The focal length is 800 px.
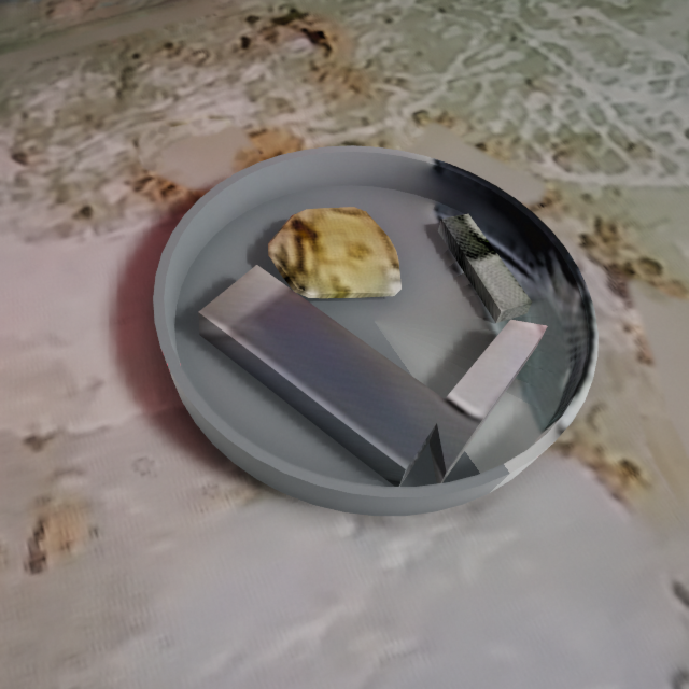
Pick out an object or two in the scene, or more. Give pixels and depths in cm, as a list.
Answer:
- yellow scrap (314, 270): 33.2 cm

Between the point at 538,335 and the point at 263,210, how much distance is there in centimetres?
13.5

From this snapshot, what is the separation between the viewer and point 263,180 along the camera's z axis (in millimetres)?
356

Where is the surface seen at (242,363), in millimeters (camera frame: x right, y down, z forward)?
(-39, 7, 307)

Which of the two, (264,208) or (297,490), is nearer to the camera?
(297,490)

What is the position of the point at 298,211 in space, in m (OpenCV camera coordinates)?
(-0.021, -0.061, 0.363)

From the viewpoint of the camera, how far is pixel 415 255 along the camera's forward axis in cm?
35.6

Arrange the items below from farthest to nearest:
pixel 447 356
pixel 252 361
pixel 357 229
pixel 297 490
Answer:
pixel 357 229
pixel 447 356
pixel 252 361
pixel 297 490

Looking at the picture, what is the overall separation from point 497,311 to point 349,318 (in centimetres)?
6.2

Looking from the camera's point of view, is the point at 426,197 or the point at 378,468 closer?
the point at 378,468

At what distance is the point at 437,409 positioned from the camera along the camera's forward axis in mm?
291

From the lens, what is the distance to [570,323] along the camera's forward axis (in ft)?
1.097

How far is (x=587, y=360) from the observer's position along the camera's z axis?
1.013ft

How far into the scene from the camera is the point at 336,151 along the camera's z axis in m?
0.363

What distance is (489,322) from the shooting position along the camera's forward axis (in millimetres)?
338

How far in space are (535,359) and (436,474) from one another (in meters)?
0.073

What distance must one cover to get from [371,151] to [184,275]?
10.5 centimetres

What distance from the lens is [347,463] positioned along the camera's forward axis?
29.1cm
